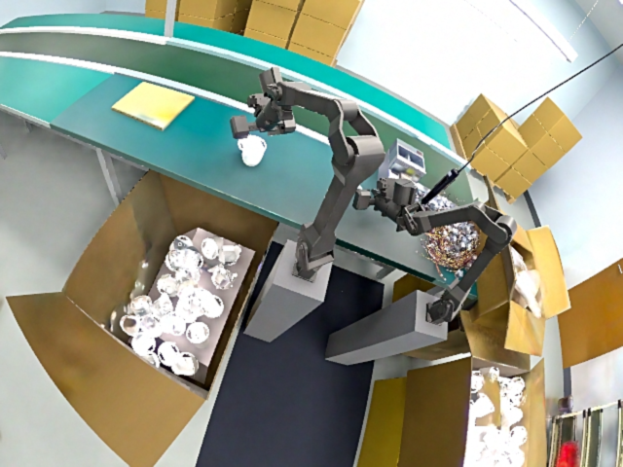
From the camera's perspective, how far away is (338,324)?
144.5 cm

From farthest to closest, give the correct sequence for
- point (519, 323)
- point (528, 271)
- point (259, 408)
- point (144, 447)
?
point (259, 408)
point (528, 271)
point (519, 323)
point (144, 447)

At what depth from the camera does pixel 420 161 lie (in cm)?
96.1

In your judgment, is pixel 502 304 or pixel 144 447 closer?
pixel 144 447

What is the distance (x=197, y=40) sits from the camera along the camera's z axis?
4.027ft

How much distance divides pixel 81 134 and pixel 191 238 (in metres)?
0.67

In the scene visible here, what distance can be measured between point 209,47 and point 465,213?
4.778 ft

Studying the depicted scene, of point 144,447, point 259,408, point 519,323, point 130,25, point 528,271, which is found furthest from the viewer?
point 130,25

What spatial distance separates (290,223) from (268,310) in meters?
0.30

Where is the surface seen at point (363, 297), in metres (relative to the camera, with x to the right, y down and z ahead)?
(0.315, 0.386, 1.589)

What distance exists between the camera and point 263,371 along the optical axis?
1186 millimetres

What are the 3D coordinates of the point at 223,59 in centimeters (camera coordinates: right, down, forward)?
(-46.0, -90.7, 116.2)

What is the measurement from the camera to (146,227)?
3.380 ft

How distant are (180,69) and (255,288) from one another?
117.9 cm

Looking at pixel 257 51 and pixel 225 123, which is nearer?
pixel 225 123

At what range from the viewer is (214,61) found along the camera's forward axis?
3.702 ft

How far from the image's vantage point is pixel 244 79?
3.636ft

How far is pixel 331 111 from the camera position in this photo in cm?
42.7

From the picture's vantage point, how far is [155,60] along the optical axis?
1003 millimetres

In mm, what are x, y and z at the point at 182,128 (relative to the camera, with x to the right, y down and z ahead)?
(-452, -367, 828)

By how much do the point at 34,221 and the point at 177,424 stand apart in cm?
156.4

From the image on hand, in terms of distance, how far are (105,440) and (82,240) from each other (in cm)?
115.9

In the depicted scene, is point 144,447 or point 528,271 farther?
point 528,271
